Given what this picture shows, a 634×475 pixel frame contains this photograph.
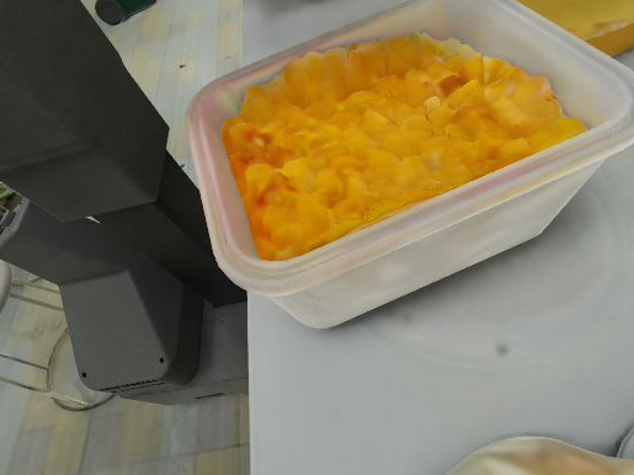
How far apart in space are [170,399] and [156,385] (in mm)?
152

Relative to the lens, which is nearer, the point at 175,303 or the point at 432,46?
the point at 432,46

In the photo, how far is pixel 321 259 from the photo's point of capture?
5.53 inches

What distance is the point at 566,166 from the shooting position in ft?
0.45

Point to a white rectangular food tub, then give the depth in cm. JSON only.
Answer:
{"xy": [500, 195], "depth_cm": 13.7}

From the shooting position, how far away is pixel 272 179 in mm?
183

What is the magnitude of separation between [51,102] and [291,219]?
1.092 feet

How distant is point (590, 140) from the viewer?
0.14m

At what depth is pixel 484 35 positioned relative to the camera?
217 millimetres

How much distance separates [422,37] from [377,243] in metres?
0.17

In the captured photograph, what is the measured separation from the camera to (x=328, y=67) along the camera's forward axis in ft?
0.72

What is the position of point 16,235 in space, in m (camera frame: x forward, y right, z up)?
(0.588, -0.509, 0.003)

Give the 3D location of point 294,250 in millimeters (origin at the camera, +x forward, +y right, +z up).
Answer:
(156, -10, -6)

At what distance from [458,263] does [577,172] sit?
0.08m

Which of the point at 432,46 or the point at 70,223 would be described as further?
the point at 70,223

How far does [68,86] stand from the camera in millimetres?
373

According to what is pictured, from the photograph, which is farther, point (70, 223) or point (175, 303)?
point (175, 303)

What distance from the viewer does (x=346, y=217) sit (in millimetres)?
160
